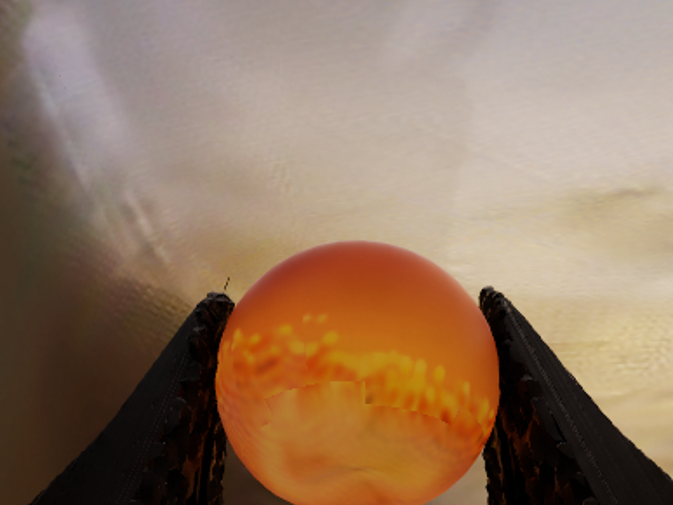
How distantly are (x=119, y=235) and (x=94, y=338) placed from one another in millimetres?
28

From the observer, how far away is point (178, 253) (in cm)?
18.2

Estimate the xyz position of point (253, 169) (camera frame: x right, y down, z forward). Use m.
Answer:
(-0.022, -0.023, 0.165)

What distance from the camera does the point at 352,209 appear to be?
6.98 inches

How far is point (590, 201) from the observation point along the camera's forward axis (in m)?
0.18

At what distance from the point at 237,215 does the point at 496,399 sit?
0.337 ft

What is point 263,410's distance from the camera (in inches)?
3.40

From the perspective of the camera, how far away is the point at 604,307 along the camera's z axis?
0.685 ft

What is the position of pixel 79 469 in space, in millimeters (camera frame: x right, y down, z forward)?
(-28, 23, 71)

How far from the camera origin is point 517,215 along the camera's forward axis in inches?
7.12

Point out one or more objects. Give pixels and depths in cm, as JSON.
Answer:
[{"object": "orange fruit", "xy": [333, 331], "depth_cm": 8.4}]

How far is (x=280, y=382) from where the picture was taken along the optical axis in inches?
3.33

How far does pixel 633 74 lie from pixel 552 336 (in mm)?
98

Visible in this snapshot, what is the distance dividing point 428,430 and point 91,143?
10.6 centimetres

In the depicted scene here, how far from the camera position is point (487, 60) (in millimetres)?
142
